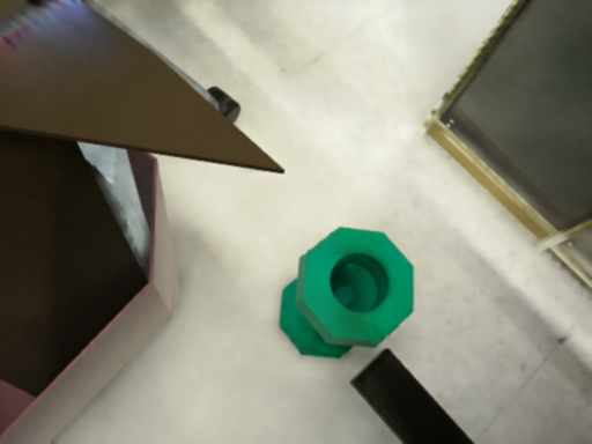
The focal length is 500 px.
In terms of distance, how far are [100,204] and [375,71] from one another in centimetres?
68.4

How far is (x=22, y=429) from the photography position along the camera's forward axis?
1.439 ft

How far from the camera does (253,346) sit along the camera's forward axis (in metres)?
0.71

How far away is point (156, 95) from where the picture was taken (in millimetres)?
215

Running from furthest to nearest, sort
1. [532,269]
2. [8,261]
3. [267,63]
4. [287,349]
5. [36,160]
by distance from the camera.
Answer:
[267,63] > [532,269] > [287,349] > [8,261] > [36,160]

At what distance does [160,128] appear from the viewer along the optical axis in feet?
0.69

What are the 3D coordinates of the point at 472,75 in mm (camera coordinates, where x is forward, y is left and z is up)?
(733, -256, 212)

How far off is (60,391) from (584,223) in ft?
2.25

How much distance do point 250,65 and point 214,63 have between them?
6.1 cm

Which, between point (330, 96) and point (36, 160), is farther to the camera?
point (330, 96)

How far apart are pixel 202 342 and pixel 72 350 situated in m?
0.20

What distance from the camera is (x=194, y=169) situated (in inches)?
31.11

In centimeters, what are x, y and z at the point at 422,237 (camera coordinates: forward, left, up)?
(80.5, -20.2, -2.5)

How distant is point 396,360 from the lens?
69.9cm

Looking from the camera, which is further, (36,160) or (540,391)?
(540,391)

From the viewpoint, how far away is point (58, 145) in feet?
0.80

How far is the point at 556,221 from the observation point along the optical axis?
2.512 feet
